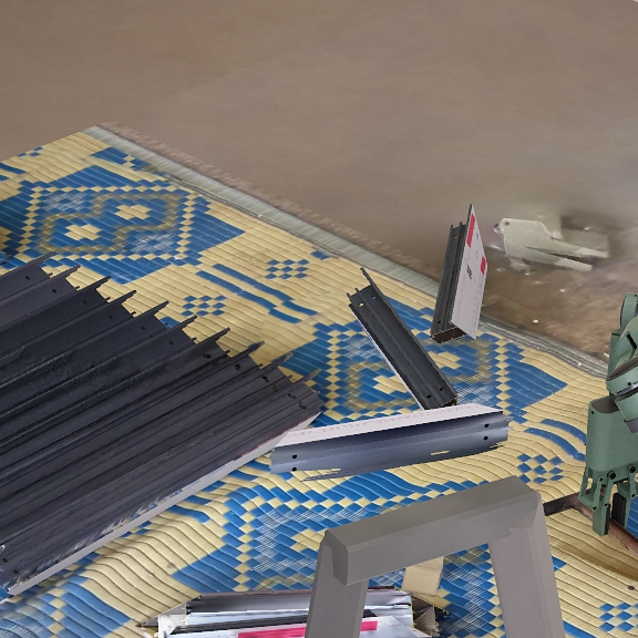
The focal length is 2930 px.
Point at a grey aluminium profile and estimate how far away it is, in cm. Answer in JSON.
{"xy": [362, 454], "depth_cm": 427.8}
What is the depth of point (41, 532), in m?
3.99
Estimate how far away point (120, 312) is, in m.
4.56
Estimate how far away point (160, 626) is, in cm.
387.2
